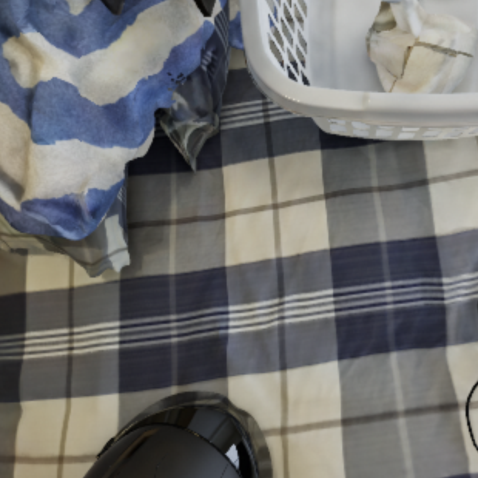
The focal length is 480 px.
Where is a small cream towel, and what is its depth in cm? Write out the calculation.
Location: (401, 37)
Edges: (371, 26), (465, 75)
Size in pixels = sqrt((465 - 371)^2 + (75 - 26)^2) = 106 px
Physical size ≈ 15.1 cm
Distance = focal length * physical size / size in pixels = 480 * 15.1 / 106 = 68.4 cm
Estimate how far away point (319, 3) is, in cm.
79.9
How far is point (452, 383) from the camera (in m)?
0.667
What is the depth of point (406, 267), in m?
0.710
